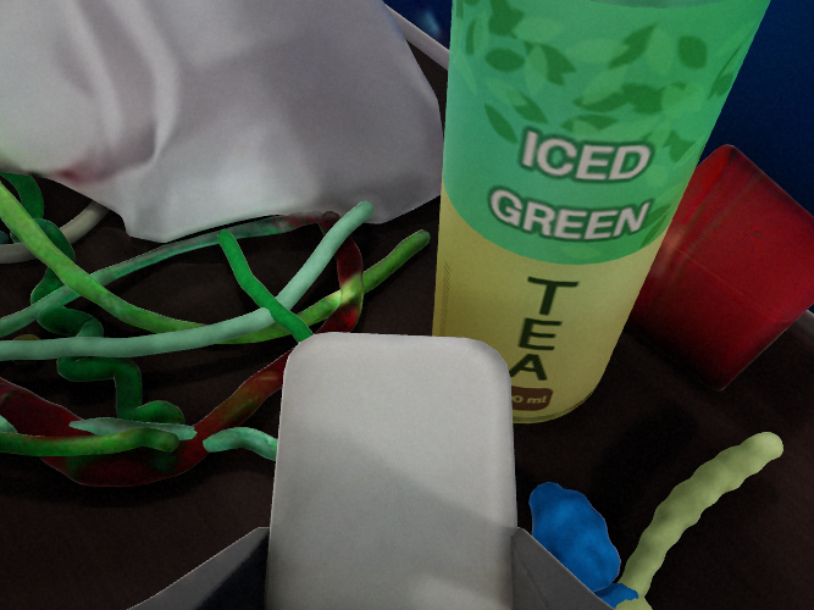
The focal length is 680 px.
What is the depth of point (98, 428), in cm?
21.1
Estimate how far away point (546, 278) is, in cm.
16.9
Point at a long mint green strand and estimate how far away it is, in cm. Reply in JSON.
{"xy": [137, 343], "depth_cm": 22.9}
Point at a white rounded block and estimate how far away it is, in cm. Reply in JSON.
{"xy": [433, 499], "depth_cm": 11.2}
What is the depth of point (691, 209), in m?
0.224
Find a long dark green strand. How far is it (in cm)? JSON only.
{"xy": [92, 445], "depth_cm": 20.6}
